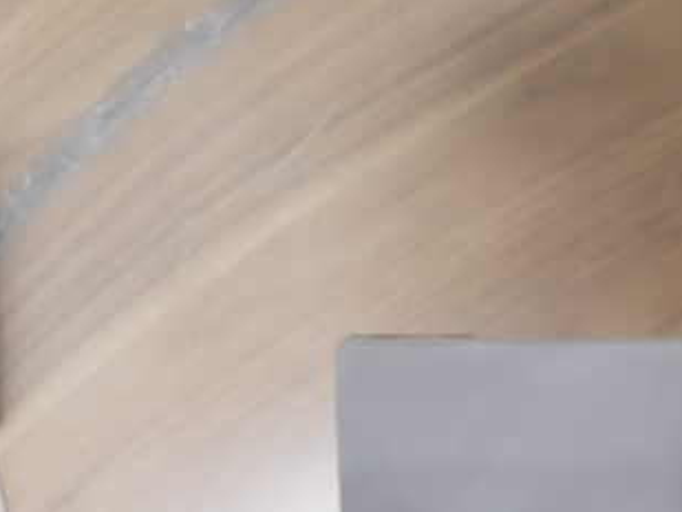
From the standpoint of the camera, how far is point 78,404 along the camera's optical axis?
284mm

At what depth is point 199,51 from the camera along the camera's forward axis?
0.269 metres

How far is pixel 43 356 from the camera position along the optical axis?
0.291 meters

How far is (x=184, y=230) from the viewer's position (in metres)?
0.268

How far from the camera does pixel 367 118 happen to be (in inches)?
9.68

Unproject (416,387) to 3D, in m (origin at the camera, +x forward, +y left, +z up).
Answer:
(0.081, -0.009, -0.016)

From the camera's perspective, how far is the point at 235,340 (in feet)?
0.853

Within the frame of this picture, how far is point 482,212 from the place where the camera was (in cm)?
23.2

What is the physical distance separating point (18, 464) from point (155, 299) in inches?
4.65

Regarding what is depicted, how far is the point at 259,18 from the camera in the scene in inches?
10.27

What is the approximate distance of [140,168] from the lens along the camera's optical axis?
0.903ft

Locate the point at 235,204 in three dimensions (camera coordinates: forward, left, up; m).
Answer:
(0.261, 0.041, 0.020)

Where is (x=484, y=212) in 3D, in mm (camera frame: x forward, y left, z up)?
(232, -50, 15)

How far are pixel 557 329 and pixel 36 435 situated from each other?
0.238 metres

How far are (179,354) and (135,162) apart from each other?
0.080 meters
